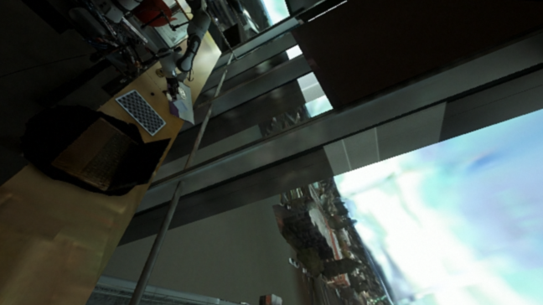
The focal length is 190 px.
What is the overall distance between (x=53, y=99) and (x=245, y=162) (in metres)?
1.654

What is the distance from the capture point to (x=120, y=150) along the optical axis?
1.089 m

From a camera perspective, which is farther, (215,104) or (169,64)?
(215,104)

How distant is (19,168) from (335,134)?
1.996m

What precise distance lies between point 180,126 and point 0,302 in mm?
1265

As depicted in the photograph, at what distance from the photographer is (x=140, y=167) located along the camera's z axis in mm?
1036

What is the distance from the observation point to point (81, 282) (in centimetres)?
81.1

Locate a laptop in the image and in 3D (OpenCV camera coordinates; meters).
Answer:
[111,168], at (-0.820, 0.079, 1.016)

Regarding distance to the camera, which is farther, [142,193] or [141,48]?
[141,48]

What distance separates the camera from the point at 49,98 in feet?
5.016

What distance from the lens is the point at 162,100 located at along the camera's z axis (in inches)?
63.23

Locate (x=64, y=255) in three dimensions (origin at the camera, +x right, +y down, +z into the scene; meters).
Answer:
(-0.817, 0.407, 0.796)

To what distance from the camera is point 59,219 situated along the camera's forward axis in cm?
82.1

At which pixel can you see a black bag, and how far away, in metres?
(49,142), 0.849 metres

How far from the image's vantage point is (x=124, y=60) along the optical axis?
136.5 cm

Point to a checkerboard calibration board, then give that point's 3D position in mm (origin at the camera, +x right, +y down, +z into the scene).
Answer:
(137, 102), at (-921, -350, 1360)

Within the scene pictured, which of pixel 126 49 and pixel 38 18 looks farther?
pixel 38 18

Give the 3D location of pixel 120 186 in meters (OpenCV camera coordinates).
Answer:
(-0.732, 0.165, 0.961)

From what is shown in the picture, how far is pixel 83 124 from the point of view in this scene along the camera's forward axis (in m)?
0.987

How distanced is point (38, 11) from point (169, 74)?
2.276ft
